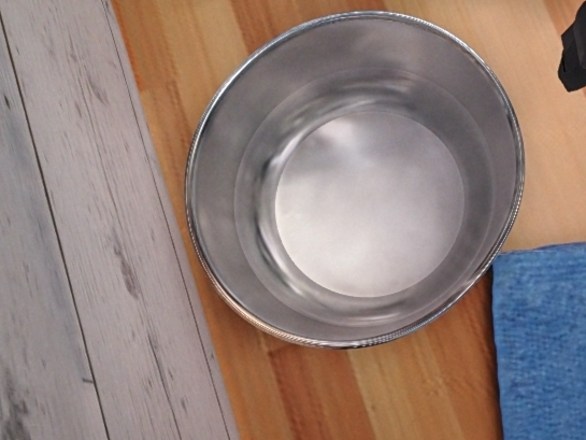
Could you check if the silver metal bowl at <395, 213> is closer to the camera than 900 millimeters? Answer yes or no. yes
depth of the spot at pixel <205, 71>
I need it in mm. Number only. 398
i need the depth for the spot at pixel <411, 309>
I need it in mm. Number only. 351
Can you tell me which is farther away, the spot at pixel <438, 233> or the spot at pixel <581, 14>? spot at pixel <438, 233>
How far does the silver metal bowl at <395, 213> sit from the spot at pixel <581, 14> in mm? Number only. 156
depth from camera for the spot at pixel <305, 386>
I need it in mm. Number only. 361
Any idea how far the spot at pixel <305, 386> is from the spot at pixel <412, 165> in mm? Number only. 93
What's the distance from my viewpoint to the spot at pixel <412, 165> in mm? Number only. 368
